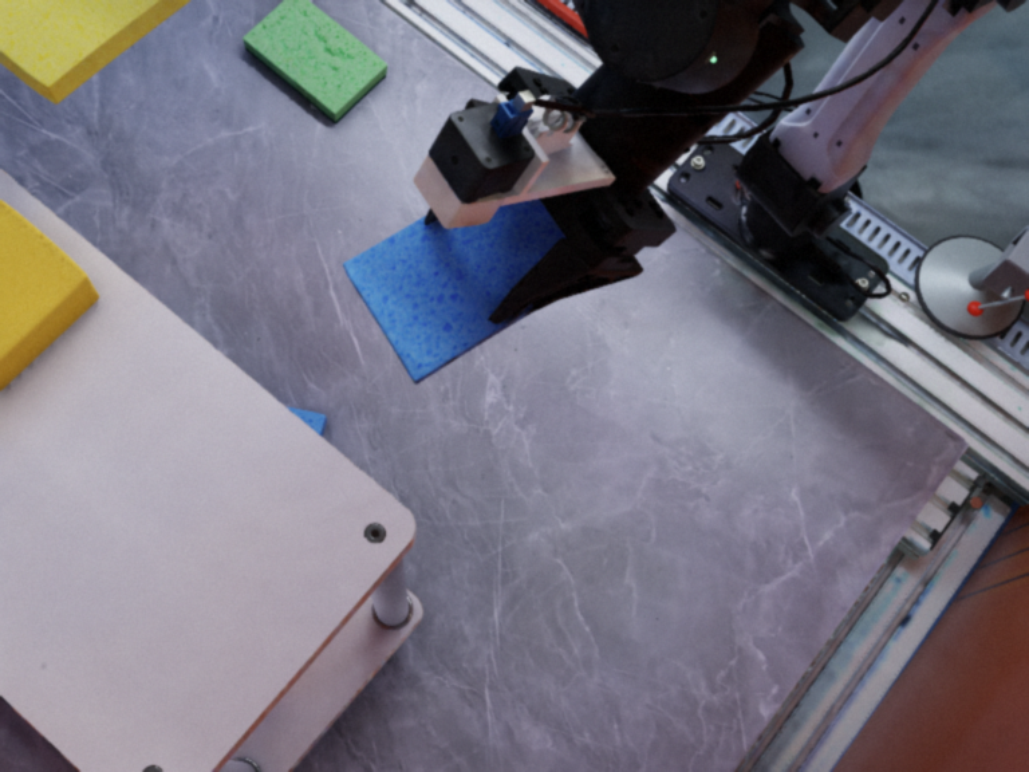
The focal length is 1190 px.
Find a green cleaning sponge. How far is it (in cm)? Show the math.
Pixel: (315, 54)
Edges: (267, 16), (364, 96)
Apparent size = √((364 - 267)² + (96 - 16)²) = 126 px
Real size ≈ 11.7 cm
Depth = focal length · real size / apparent size = 1190 · 11.7 / 126 = 110.5 cm
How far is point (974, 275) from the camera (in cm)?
103.9
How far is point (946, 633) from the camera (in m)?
0.967
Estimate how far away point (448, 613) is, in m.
0.952
